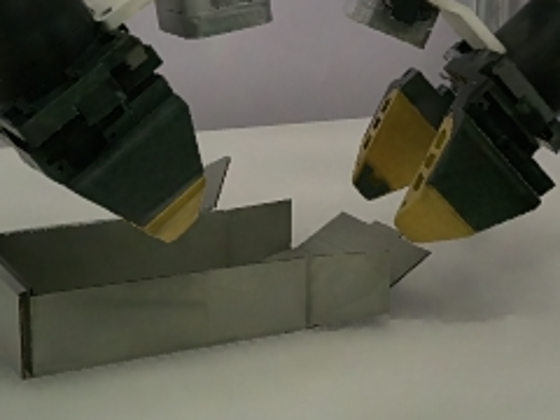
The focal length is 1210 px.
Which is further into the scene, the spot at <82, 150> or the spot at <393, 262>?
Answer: the spot at <393, 262>
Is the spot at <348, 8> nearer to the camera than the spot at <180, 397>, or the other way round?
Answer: the spot at <180, 397>
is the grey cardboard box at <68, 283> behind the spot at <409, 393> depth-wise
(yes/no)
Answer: yes
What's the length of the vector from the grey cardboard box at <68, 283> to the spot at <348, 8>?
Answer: ~21.0 cm
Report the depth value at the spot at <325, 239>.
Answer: ~70.9 cm
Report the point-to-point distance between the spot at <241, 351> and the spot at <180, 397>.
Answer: ~6.1 cm
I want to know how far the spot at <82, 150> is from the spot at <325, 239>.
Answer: ~23.2 cm
